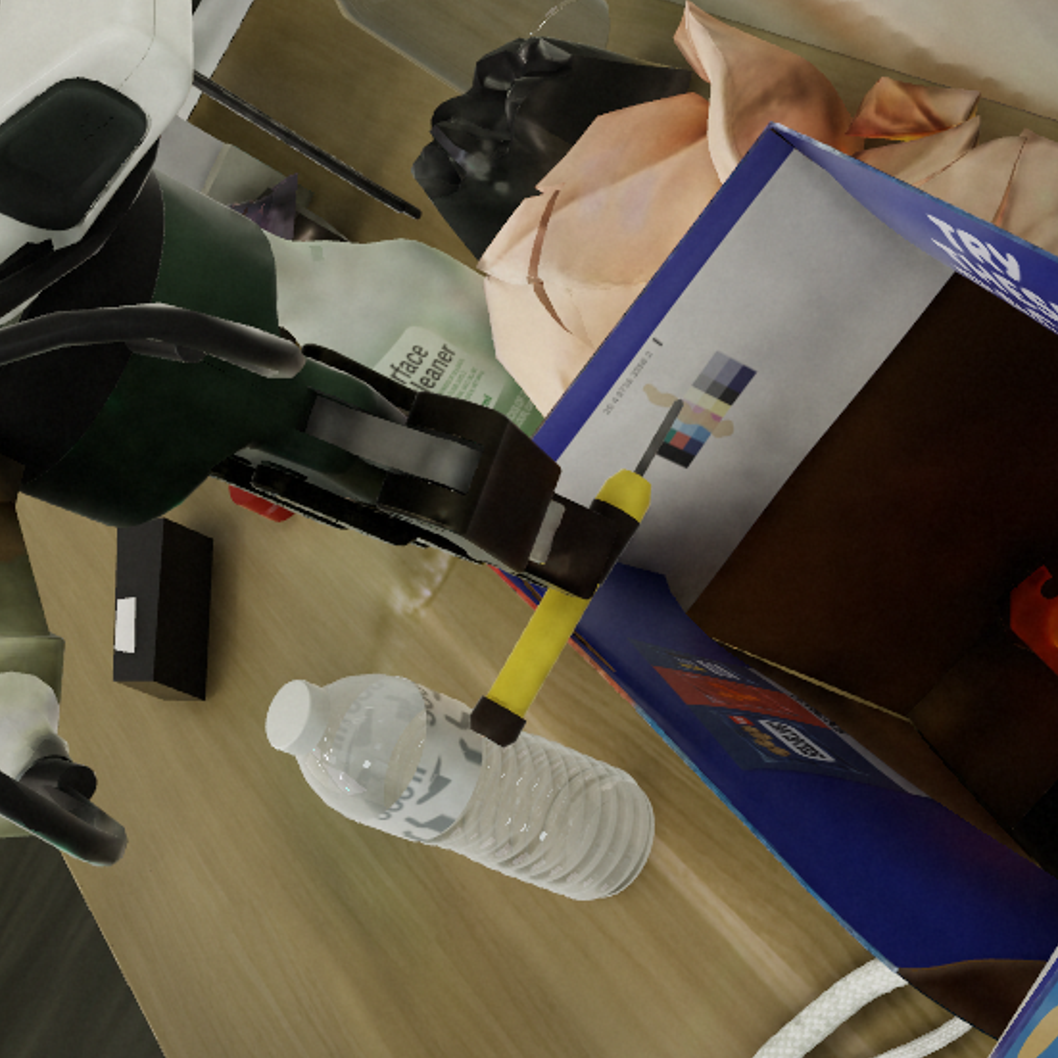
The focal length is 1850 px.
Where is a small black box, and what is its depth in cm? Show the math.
Pixel: (150, 600)
Opposite edges: (115, 606), (208, 610)
Size in the image = sqrt((208 - 115)^2 + (610 - 606)^2) = 93 px
Actual size ≈ 6.3 cm
Distance = focal length * actual size / size in the image = 1850 * 6.3 / 93 = 125.3 cm
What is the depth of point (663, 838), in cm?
81.2
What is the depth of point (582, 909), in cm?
83.5
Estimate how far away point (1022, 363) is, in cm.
64.0
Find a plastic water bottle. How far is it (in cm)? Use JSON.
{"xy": [482, 809], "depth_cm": 75.6}
